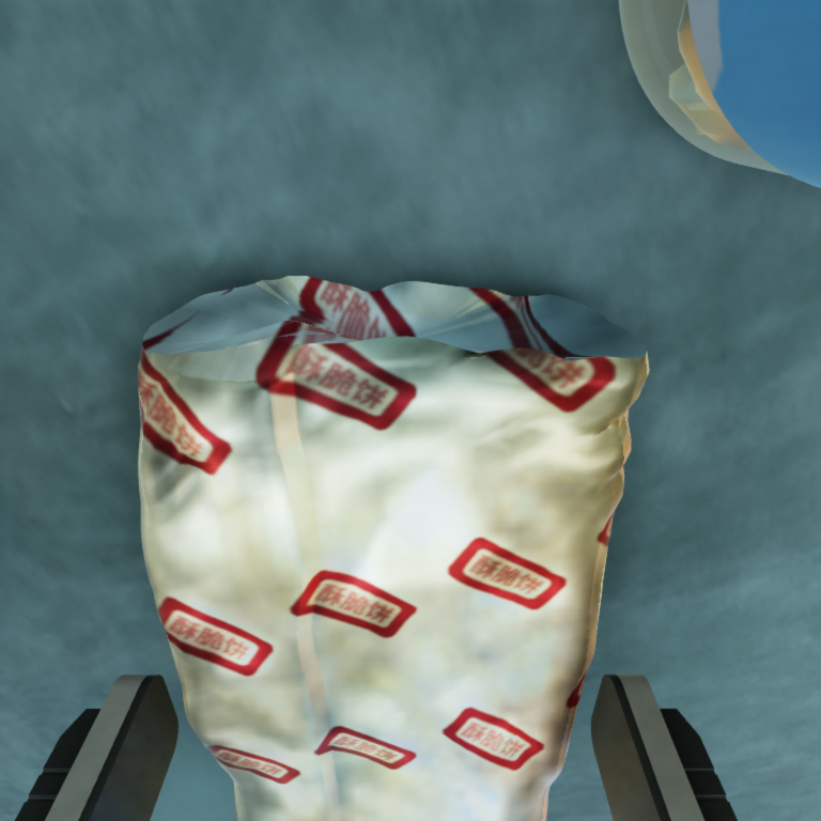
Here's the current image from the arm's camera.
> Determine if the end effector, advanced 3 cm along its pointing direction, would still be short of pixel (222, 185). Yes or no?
no
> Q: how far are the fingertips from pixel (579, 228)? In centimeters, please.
9.4 cm
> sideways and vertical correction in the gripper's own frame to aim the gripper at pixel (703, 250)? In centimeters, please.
5.3 cm to the right; 8.3 cm up
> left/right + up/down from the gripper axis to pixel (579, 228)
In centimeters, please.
3.2 cm to the right; 8.6 cm up
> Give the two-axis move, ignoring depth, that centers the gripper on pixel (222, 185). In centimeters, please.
2.4 cm to the left; 9.3 cm up
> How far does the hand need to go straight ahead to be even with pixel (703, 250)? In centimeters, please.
1.8 cm
